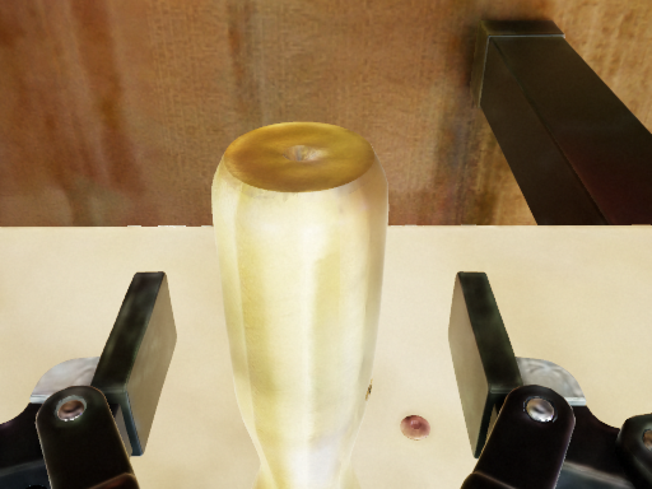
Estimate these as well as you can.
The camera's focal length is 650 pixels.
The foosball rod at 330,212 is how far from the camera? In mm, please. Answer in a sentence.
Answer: Seen from the camera, the foosball rod at 330,212 lies at a depth of 114 millimeters.
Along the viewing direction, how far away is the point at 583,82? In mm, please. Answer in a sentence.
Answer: The range from the camera to the point at 583,82 is 738 millimeters.
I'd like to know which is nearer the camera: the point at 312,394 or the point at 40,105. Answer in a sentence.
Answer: Of the point at 40,105 and the point at 312,394, the one nearer the lens is the point at 312,394.
